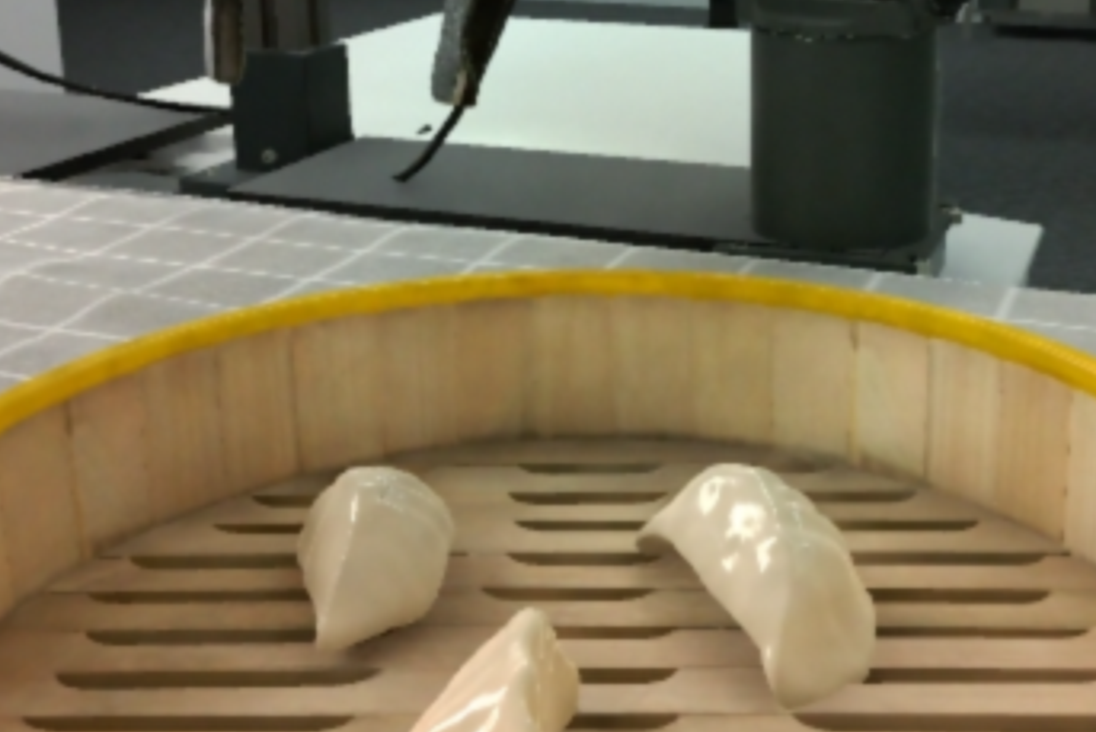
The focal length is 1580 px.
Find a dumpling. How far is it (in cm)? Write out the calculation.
Position in the image: (832, 644)
Edge pixels: (687, 485), (865, 679)
Size in the image = √((865 − 687)² + (679 − 485)²) = 263 px
Actual size ≈ 4.7 cm
Depth = focal length × actual size / size in the image = 1580 × 4.7 / 263 = 28.2 cm
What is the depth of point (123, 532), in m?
0.304
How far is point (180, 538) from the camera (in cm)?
30.7
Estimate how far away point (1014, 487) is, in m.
0.312
